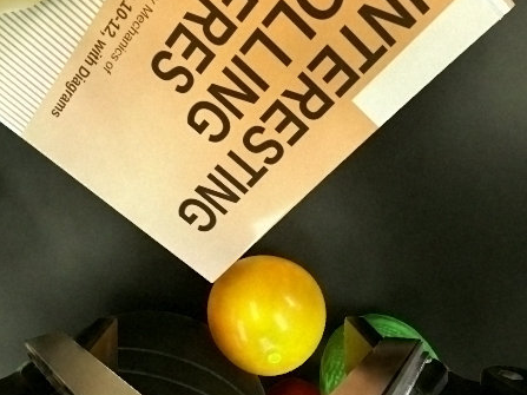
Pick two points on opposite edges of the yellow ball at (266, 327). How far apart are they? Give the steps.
Real size ≈ 6.9 cm
Opposite edges: (266, 256), (266, 376)
Size in pixels = 376 - 256 = 120 px
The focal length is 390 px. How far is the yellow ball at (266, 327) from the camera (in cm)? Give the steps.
Depth = focal length × real size / size in pixels = 390 × 6.9 / 120 = 22.4 cm
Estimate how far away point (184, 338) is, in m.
0.231
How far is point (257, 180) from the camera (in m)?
0.193
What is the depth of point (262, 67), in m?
0.171
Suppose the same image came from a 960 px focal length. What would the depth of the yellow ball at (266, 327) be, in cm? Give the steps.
Depth = focal length × real size / size in pixels = 960 × 6.9 / 120 = 55.2 cm
